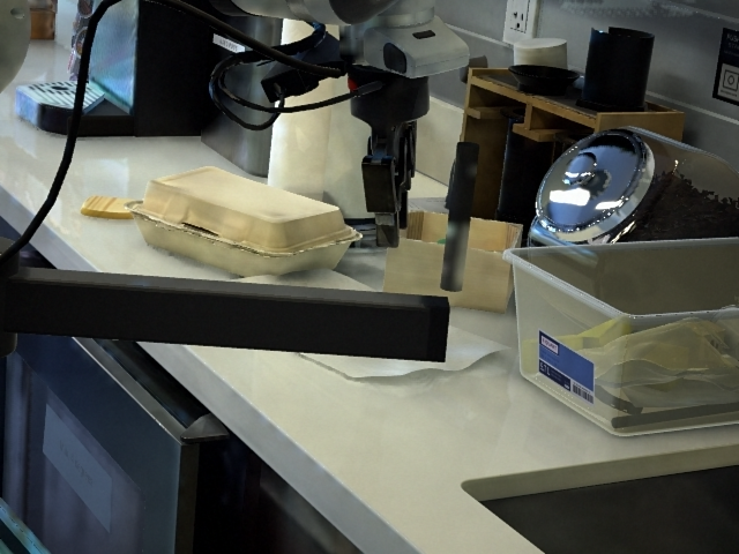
How far does the camera sit from the takeaway food container seen at [277, 241]?
A. 3.10 metres
B. 1.66 metres
C. 5.78 metres
B
Camera distance of the drip tray grate seen at [45, 95]?
A. 4.05 metres
B. 0.75 metres
C. 2.31 metres
D. 1.32 metres
C
Depth of the black cylinder seen at [622, 74] from the viewer?
A. 3.56 metres
B. 2.48 metres
C. 1.21 metres
D. 1.73 metres
D
Q: distance between the black cylinder seen at [622, 74] and the drip tray grate seen at [45, 95]?
A. 0.93 metres
B. 1.46 metres
C. 0.59 metres
D. 0.38 metres
A
I'd like the distance from the camera to the point at [537, 504].
A. 0.67 metres
B. 2.54 metres
C. 1.30 metres
D. 0.34 metres
C
Length of the straight line joining the takeaway food container seen at [277, 241] and the point at [46, 455]?
A. 0.35 metres
B. 0.19 metres
C. 0.67 metres
D. 1.26 metres
A
Estimate the real-world distance between the point at [537, 504] and the point at [148, 444].
A. 0.77 metres
B. 0.37 metres
C. 1.58 metres
D. 0.18 metres
B
What is the true 3D distance from the point at [718, 94] to the point at [95, 330]?
A. 1.15 metres
B. 2.26 metres
C. 4.48 metres
D. 0.58 metres
A
